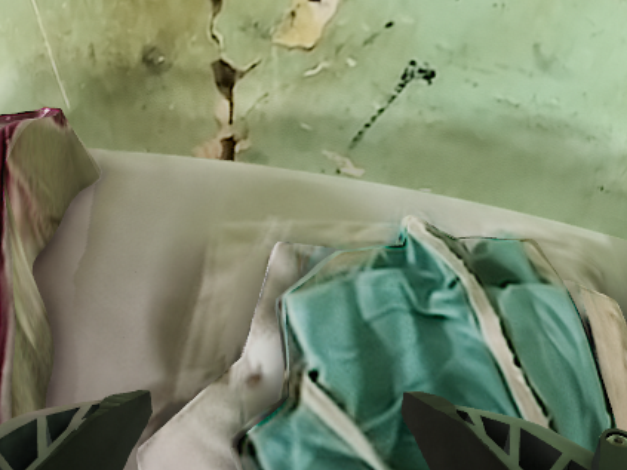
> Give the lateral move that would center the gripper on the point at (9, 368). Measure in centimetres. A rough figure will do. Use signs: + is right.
-10
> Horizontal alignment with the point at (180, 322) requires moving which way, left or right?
left
